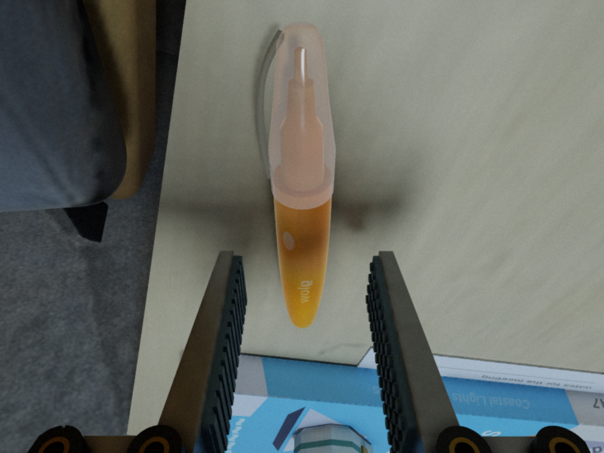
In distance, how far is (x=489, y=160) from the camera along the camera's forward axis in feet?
0.503

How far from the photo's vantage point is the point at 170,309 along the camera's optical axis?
228 millimetres

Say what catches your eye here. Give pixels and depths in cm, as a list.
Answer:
- orange pen (296,265): 16.4 cm

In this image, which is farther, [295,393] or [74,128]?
[74,128]

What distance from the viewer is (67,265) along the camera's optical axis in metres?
0.486

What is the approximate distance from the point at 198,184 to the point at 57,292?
38.3 cm

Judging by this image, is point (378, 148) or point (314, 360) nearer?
point (378, 148)

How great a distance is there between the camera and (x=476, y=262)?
19.7 cm

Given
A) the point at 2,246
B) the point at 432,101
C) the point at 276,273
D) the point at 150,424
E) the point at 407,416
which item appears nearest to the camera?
the point at 407,416

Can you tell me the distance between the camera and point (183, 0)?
79.6 centimetres

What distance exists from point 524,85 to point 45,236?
52.8cm

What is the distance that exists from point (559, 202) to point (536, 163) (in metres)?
0.026

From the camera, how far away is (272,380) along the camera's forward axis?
0.844ft

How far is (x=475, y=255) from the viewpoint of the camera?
0.193 metres

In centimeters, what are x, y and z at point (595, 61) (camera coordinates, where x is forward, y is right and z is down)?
(12.6, 8.6, -4.8)

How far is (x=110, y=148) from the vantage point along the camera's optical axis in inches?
14.38

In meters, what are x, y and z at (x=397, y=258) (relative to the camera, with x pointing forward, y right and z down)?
(0.195, 0.043, 0.015)

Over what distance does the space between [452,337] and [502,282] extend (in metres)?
0.056
